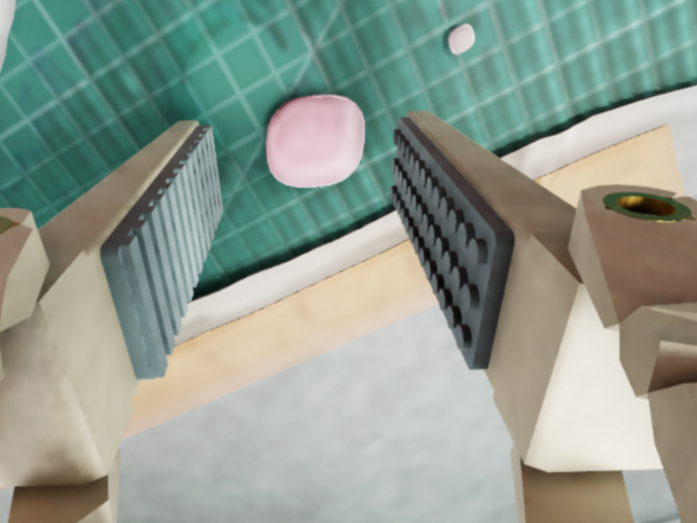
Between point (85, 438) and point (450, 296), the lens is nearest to point (85, 438).
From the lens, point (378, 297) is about 13.7 centimetres away.
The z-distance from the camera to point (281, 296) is 13.3 centimetres.
